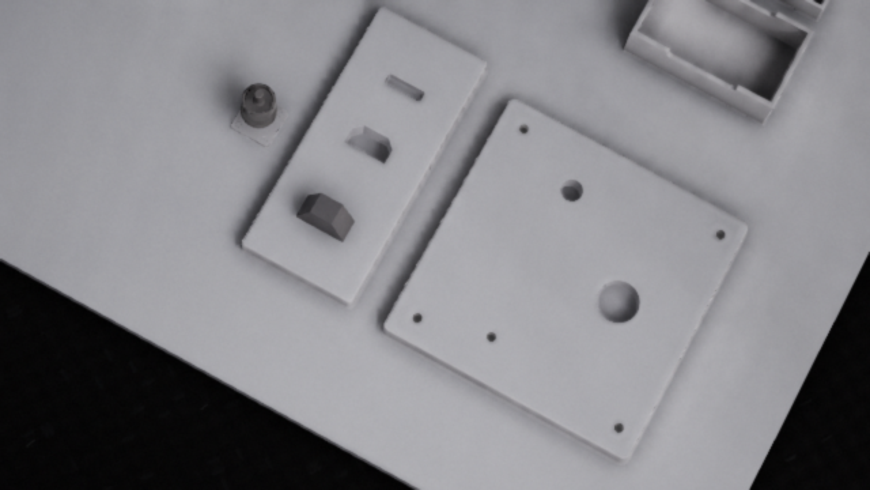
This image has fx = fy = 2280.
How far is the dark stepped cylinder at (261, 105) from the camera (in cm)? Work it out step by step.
Real span ~ 1.4 cm
Edge pixels: (240, 105), (276, 105)
Apparent span = 276 - 240 = 36 px
Distance = focal length * real span / apparent span = 2280 * 1.4 / 36 = 88.7 cm
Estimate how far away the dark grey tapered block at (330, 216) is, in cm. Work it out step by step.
Real span ~ 2.1 cm
Edge pixels: (304, 202), (350, 228)
Apparent span = sqrt((350 - 304)**2 + (228 - 202)**2) = 53 px
Distance = focal length * real span / apparent span = 2280 * 2.1 / 53 = 90.3 cm
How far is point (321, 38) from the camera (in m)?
0.939
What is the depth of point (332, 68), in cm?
93.6
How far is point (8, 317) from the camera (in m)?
0.907
